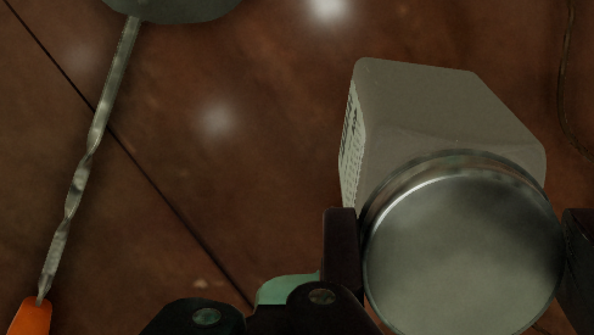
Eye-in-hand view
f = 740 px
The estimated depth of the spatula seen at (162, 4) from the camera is 25.2 centimetres.
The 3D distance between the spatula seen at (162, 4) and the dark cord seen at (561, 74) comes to 13.7 centimetres.
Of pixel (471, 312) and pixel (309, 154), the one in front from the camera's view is pixel (471, 312).
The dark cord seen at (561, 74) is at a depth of 25.0 centimetres.
